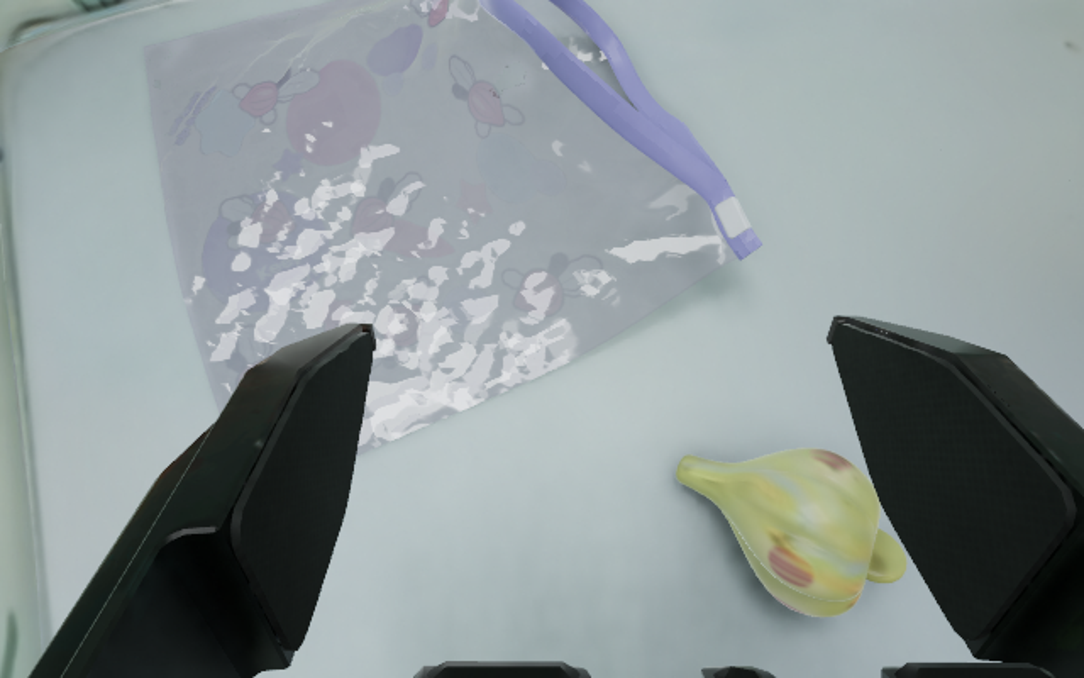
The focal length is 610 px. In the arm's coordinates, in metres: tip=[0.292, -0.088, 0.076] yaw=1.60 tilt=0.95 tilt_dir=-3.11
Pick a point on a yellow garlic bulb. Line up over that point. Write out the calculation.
Yellow garlic bulb: pixel (779, 516)
Spot straight below the gripper: (573, 459)
Offset right in the image ≈ 0.071 m
Offset up in the image ≈ -0.026 m
Image right, in the arm's axes = (cos(yaw), sin(yaw)) = (cos(1.60), sin(1.60)) = (-0.029, 1.000)
Image up, in the arm's axes = (-sin(yaw), cos(yaw)) = (-1.000, -0.029)
Move = offset right × image right + offset up × image up = 0.071 × (-0.029, 1.000) + (-0.026) × (-1.000, -0.029) = (0.024, 0.072) m
New position = tip + move = (0.292, -0.088) + (0.024, 0.072) = (0.316, -0.016) m
Distance to move = √(0.024² + 0.072²) = 0.076 m
Lined up before the move (within 0.02 m)? 0.076 ≥ 0.02, so no
